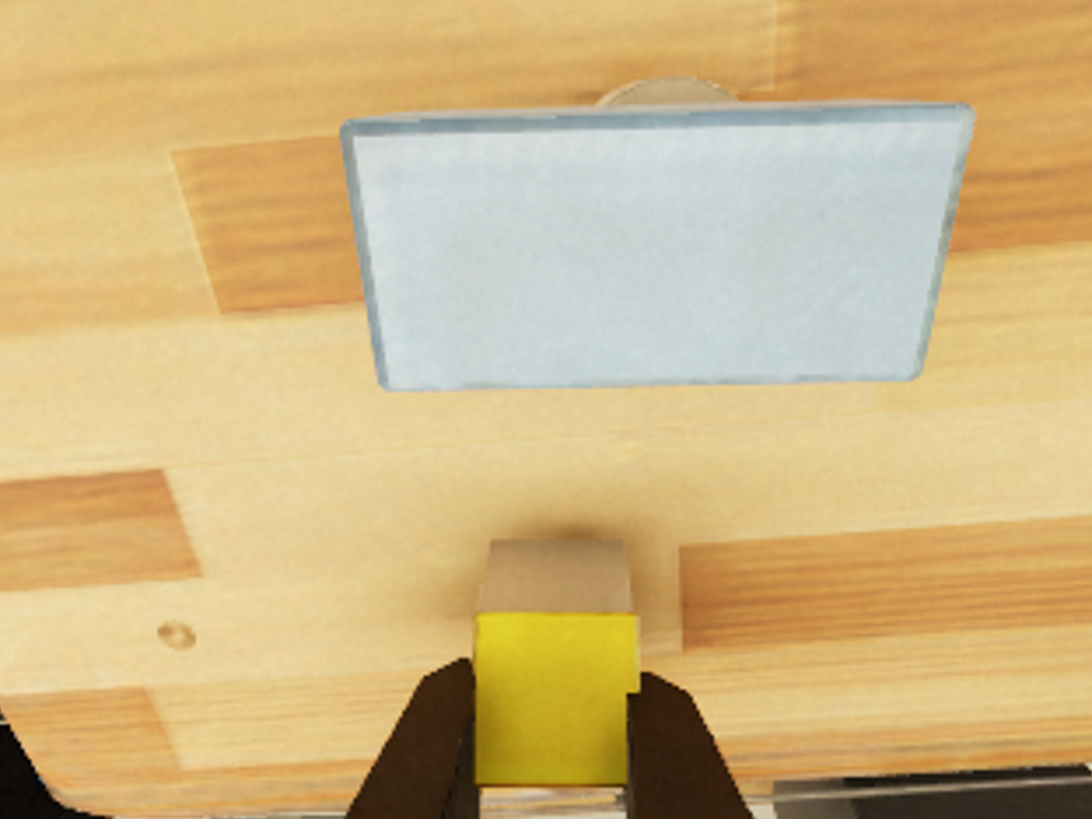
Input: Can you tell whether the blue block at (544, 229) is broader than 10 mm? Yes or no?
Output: yes
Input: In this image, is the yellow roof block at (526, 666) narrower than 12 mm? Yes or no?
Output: no
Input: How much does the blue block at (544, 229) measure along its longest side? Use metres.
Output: My estimate is 0.059 m.
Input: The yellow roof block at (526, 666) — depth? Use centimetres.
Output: I'd say 12.3 cm.
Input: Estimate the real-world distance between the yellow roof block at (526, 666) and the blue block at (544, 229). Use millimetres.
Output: It's about 81 mm.
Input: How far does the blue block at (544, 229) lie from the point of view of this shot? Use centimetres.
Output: The blue block at (544, 229) sits about 7.0 cm away.
